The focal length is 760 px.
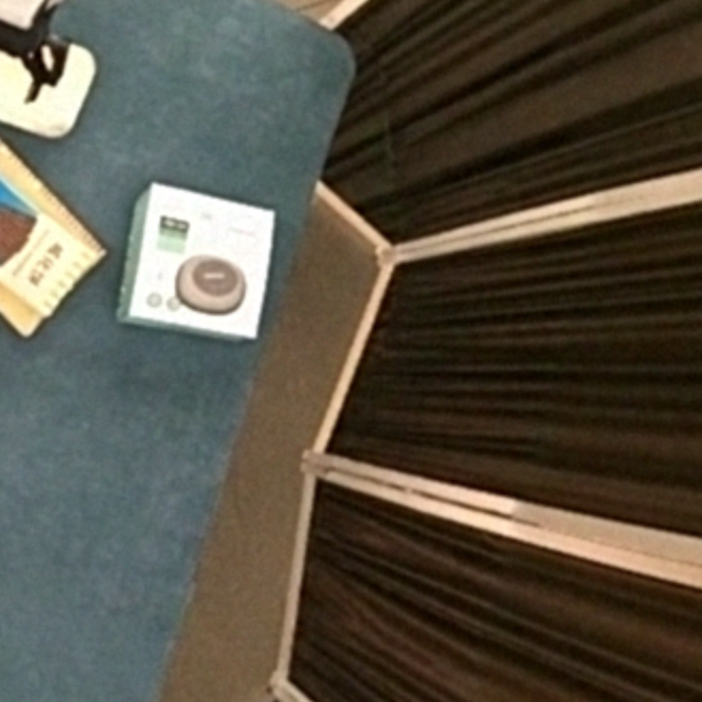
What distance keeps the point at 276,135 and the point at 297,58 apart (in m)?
0.13

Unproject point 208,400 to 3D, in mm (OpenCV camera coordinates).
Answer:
(-193, 67, 1015)

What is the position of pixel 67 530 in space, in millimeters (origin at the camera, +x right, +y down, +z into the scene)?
(-367, 237, 925)

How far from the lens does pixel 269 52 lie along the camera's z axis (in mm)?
1064

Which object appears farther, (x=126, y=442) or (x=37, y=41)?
(x=126, y=442)

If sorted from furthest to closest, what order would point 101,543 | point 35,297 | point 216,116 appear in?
point 216,116, point 101,543, point 35,297

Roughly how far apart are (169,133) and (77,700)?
79.2cm

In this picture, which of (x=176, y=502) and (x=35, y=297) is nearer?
(x=35, y=297)

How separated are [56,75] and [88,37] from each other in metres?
0.21

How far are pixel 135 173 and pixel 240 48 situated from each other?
0.25 m

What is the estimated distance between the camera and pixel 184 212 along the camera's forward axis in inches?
35.76

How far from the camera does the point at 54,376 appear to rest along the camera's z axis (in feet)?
3.03

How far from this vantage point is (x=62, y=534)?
0.92m

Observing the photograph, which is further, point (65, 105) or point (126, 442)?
point (126, 442)

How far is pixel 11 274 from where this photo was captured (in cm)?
85.4

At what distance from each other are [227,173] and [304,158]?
0.399 ft

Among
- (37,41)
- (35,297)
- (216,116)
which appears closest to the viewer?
(37,41)

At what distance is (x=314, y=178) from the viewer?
109.2cm

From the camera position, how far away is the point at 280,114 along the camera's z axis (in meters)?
1.07

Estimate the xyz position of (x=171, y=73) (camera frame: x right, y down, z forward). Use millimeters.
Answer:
(-252, -388, 998)

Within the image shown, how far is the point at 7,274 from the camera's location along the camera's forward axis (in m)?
0.85

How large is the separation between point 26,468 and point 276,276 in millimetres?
432

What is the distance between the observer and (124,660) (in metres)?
0.95
